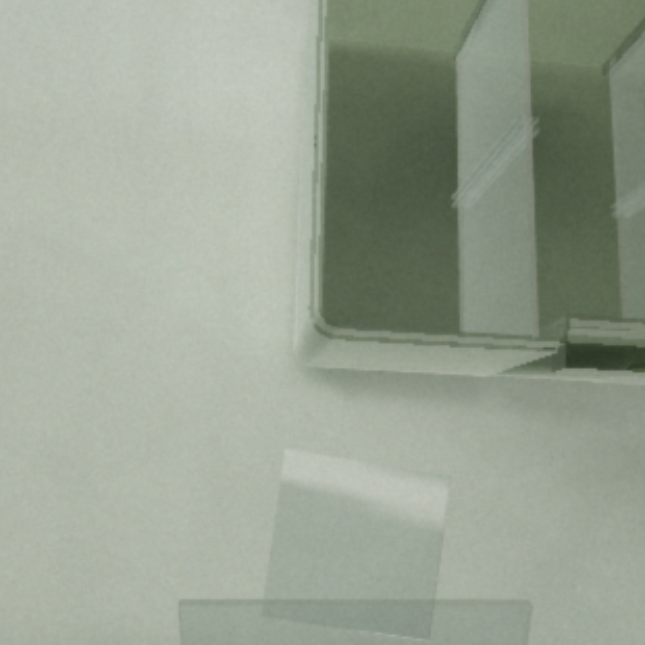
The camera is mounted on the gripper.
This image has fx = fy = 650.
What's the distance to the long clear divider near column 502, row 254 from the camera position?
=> 18.0 cm
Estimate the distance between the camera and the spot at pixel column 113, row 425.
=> 18.5 cm
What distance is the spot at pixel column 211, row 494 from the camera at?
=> 18.5 cm
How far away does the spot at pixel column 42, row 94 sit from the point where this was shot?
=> 20.7 cm
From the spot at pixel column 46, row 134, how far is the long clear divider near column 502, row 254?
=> 14.1 cm
